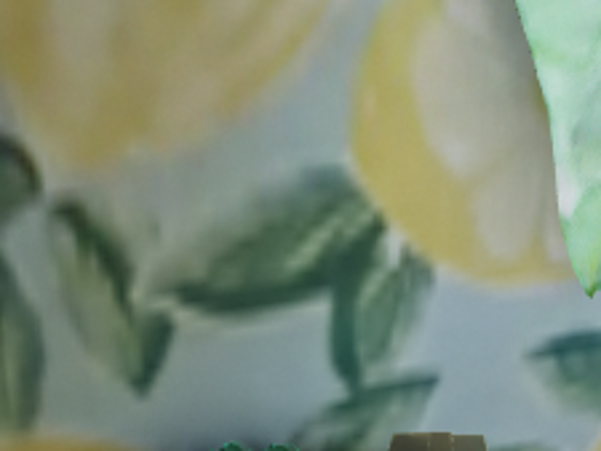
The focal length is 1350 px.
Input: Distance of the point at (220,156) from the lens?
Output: 25 centimetres
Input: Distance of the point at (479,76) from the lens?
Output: 26 centimetres
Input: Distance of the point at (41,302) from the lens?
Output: 25 centimetres
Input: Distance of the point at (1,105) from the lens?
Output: 24 centimetres
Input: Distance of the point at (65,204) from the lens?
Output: 25 centimetres
